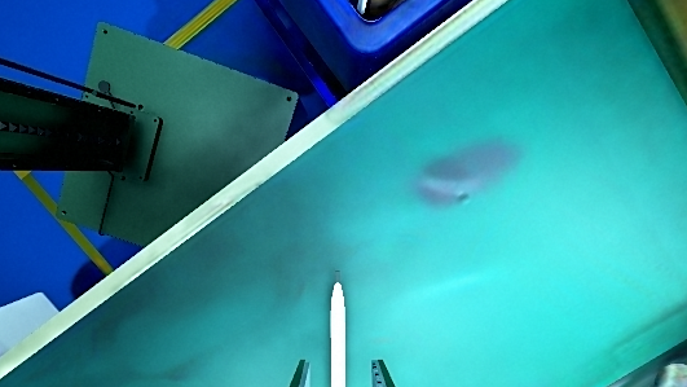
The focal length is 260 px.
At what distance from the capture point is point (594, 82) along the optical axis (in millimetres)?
179

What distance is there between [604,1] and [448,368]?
0.272 meters

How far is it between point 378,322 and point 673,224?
0.222 meters

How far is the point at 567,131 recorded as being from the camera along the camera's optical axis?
0.181 meters

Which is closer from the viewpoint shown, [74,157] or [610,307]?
[610,307]

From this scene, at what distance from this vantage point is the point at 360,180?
181 mm

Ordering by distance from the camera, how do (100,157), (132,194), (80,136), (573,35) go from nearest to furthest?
1. (573,35)
2. (80,136)
3. (100,157)
4. (132,194)

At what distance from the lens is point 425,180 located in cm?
18.2

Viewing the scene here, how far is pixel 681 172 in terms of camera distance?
7.29 inches

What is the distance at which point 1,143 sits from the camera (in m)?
0.407

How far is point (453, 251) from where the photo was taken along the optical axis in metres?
0.186

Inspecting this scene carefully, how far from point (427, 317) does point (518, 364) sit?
0.263ft

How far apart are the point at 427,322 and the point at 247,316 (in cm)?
13.5

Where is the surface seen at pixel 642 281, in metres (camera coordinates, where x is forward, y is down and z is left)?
(0.190, 0.066, -0.218)

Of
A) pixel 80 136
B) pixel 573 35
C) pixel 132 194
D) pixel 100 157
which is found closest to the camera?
pixel 573 35

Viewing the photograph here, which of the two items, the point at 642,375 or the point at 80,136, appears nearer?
the point at 642,375

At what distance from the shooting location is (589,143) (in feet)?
0.598

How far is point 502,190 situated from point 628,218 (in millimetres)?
92

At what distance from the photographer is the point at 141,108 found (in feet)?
2.121

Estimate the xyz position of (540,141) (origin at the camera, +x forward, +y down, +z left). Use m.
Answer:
(0.181, -0.034, -0.134)

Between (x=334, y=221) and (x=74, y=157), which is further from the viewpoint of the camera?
(x=74, y=157)

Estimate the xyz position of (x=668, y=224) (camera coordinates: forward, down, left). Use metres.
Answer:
(0.188, 0.023, -0.230)

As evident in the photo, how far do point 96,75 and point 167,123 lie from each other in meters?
0.202
